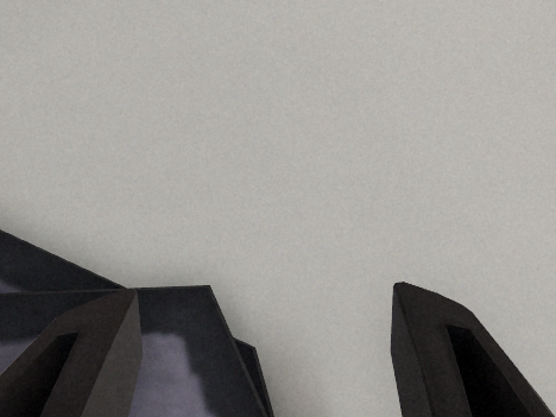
Note to self: check how much farther pixel (486,18) is from the camera than pixel (132,326). In centimeters, please. By about 9.4 centimeters.
Where along the depth axis is pixel (335,323), counting from the camera, in centimeters? Depth: 12.9 centimeters.
Please tell me the depth of pixel (130,348) as seen from the camera. In centimeters, please. Its depth is about 8.3 centimeters.
How far back from the lens is pixel (550,130), in centimeters? Estimated at 16.5 centimeters.
So how far away from us is pixel (506,155) in this picture, in centimeters? I'd estimate 15.8 centimeters.
For this image, determine the depth of pixel (327,13). In centimeters, please. I'd estimate 16.5 centimeters.
